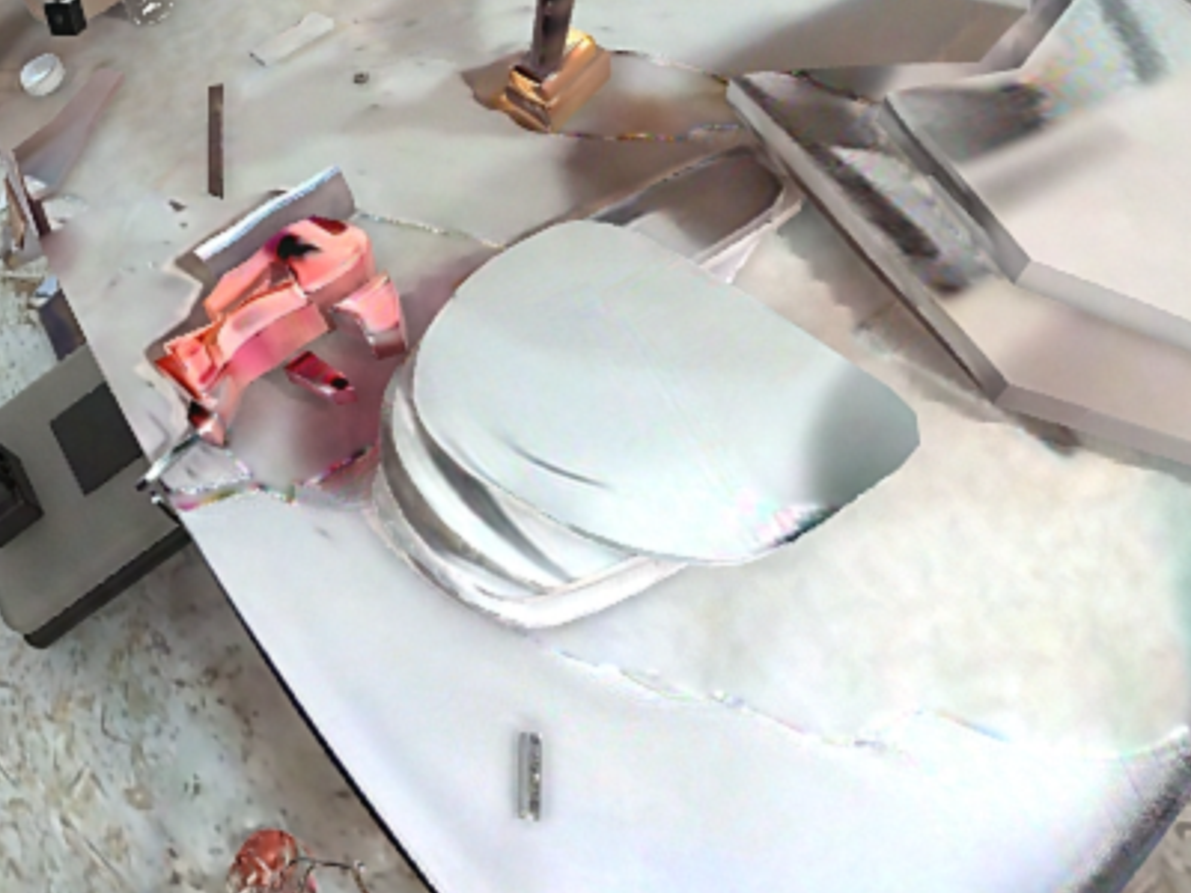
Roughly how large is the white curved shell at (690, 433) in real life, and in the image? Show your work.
Real span: about 33.8 cm
Endpoints: (455, 293), (830, 517)
Apparent span = sqrt((830 - 455)^2 + (517 - 293)^2) = 437 px
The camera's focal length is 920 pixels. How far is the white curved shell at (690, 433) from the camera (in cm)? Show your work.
Distance = focal length * real span / apparent span = 920 * 33.8 / 437 = 71.2 cm
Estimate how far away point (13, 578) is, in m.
1.55
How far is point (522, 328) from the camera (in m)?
0.72
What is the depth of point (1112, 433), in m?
0.66
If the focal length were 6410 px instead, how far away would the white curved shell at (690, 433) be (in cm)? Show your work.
Distance = focal length * real span / apparent span = 6410 * 33.8 / 437 = 495.8 cm
